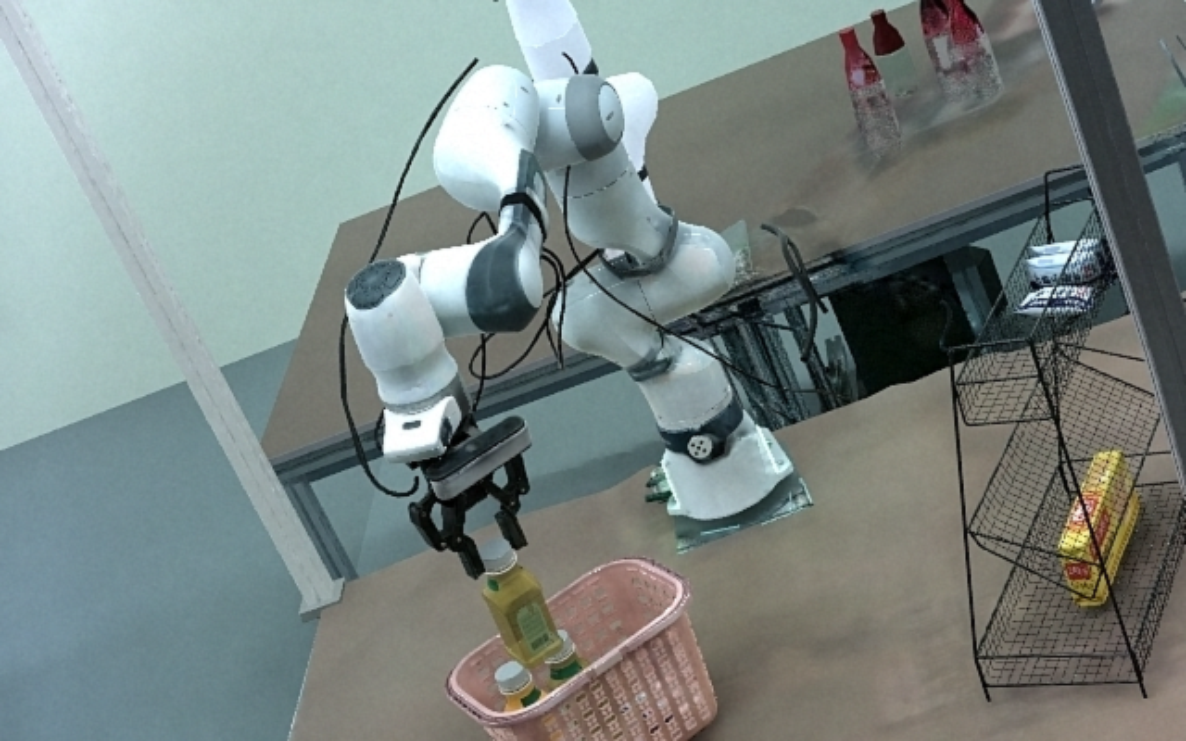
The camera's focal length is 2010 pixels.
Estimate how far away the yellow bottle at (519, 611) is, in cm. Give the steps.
True size ≈ 6.4 cm
Endpoints: (495, 622), (544, 601)
Size in pixels = √((544 - 495)² + (622 - 601)²) = 53 px
Distance from the camera = focal length · true size / size in pixels = 2010 · 6.4 / 53 = 242.7 cm
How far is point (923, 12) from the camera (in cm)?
381.6
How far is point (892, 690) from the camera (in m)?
2.316
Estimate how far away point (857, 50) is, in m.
3.707
